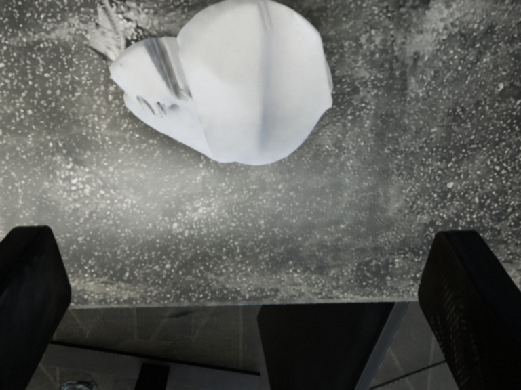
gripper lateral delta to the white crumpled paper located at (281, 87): 1.3 cm to the right.
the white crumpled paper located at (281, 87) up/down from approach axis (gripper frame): 0.4 cm up.
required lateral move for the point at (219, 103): Left.
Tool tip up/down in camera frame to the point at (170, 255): Down.
